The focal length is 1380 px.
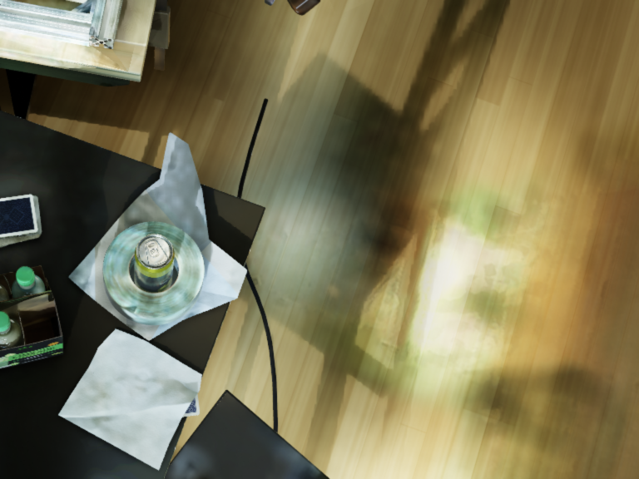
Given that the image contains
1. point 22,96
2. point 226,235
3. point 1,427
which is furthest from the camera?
point 22,96

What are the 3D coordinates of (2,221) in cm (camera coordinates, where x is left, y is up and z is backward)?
(49.0, 2.8, -213.8)

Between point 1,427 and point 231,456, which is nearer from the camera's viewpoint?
point 1,427

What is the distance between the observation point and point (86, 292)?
2.136 m

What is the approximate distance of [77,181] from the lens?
7.201 feet

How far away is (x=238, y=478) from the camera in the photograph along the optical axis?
2.369 meters

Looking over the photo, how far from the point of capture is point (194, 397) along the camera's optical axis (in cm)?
209.4

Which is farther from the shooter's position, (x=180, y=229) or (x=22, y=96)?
(x=22, y=96)

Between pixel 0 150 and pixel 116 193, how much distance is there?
19.6 cm

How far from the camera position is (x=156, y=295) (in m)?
2.102

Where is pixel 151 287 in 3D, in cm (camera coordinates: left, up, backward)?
(25.4, -7.2, -209.3)

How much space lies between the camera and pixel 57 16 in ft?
7.177

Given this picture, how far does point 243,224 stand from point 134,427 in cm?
36.9

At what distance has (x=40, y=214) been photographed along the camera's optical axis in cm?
216.9

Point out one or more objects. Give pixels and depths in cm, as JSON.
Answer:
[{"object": "white paper napkin", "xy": [151, 403], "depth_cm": 208.3}]

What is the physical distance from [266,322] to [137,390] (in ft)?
2.834

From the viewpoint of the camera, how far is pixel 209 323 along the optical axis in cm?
214.9

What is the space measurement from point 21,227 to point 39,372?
9.00 inches
